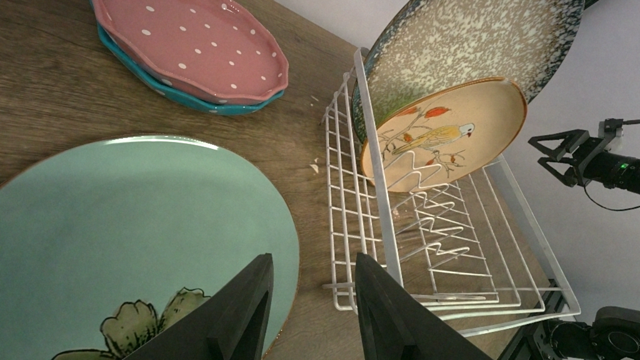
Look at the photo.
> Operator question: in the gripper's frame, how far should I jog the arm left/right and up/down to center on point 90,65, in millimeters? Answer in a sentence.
The alignment correction needed for point 90,65 in the gripper's frame is 208 mm to the left and 87 mm up.
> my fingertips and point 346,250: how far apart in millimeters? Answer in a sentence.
The gap is 118 mm.
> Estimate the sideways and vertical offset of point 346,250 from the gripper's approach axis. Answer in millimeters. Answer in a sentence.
Shift 27 mm to the right and 73 mm down.
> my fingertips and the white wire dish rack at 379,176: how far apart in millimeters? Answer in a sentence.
The gap is 106 mm.
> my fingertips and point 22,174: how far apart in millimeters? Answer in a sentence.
The gap is 185 mm.
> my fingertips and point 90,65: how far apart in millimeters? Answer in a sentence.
The gap is 271 mm.
